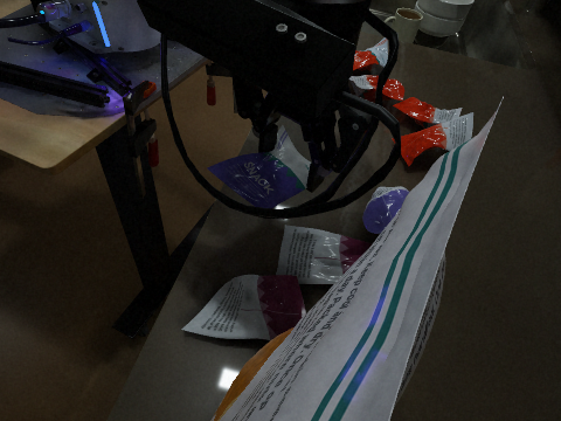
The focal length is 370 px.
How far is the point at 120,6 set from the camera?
66.8 centimetres

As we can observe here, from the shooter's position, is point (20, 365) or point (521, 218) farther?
point (20, 365)

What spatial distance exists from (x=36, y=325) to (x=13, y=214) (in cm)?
51.2

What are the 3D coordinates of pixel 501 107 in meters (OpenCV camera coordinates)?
(0.386, -0.180, 0.637)

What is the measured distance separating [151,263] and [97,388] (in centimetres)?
41.7

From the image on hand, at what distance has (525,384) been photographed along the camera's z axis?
332mm

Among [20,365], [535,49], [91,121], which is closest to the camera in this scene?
[91,121]

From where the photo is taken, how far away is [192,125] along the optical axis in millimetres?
1924

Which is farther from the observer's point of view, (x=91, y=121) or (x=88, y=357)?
(x=88, y=357)

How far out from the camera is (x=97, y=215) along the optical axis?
59.00 inches

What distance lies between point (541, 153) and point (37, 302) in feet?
4.779

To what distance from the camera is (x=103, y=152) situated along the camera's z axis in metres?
0.751

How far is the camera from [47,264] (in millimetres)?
1338

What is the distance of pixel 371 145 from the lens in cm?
52.8

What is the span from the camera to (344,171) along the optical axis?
0.241m

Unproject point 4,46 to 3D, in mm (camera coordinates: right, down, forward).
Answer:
(-548, -325, 739)

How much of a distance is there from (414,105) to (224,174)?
354 millimetres
